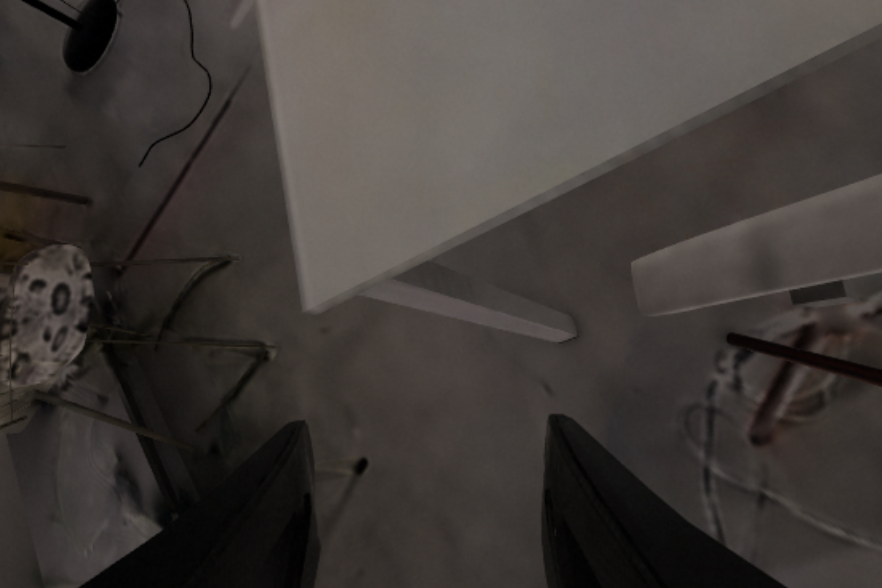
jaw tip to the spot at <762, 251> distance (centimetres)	10.5
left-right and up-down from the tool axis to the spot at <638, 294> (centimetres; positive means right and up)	(+7.5, -2.0)
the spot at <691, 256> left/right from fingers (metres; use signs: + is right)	+0.080
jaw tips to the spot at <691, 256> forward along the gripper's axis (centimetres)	7.3
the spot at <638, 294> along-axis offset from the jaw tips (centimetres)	9.2
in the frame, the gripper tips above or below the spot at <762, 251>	below
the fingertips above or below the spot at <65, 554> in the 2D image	above
